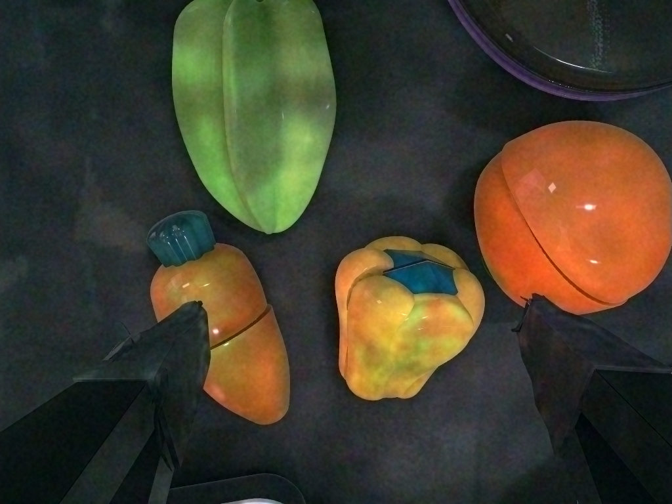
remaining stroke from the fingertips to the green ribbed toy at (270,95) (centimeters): 8
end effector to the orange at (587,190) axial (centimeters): 5
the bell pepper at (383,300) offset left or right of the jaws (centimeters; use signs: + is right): +1
